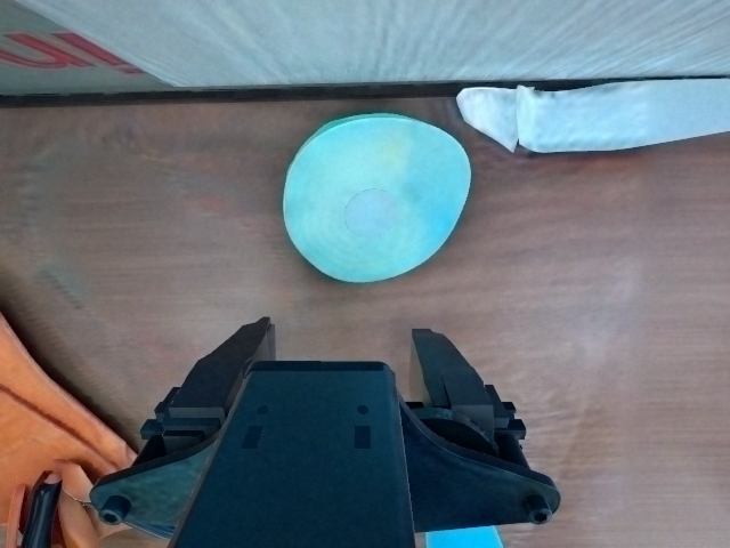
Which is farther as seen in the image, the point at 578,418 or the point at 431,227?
the point at 578,418

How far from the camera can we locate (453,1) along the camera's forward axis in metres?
0.073

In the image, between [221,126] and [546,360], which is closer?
[221,126]

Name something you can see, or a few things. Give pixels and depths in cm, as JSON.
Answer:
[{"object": "turquoise rounded toy", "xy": [343, 193], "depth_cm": 11.3}]

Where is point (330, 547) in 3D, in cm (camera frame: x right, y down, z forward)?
(-0.4, 2.9, 3.9)

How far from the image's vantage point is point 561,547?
22.4 cm

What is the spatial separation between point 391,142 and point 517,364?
0.125 meters

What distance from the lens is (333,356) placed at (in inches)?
6.89

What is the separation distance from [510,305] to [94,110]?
183 millimetres

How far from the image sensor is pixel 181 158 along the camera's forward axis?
14.2cm

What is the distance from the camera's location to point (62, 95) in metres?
0.144

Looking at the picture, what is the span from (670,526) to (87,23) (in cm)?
34.1

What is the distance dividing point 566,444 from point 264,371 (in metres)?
0.192

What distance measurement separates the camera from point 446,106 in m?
0.135

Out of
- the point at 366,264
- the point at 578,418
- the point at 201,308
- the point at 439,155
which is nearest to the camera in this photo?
the point at 439,155

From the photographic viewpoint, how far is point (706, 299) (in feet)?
0.536

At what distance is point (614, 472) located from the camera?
20.1 centimetres

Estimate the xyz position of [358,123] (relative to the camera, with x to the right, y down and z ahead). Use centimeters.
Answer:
(-0.2, -4.1, 10.1)
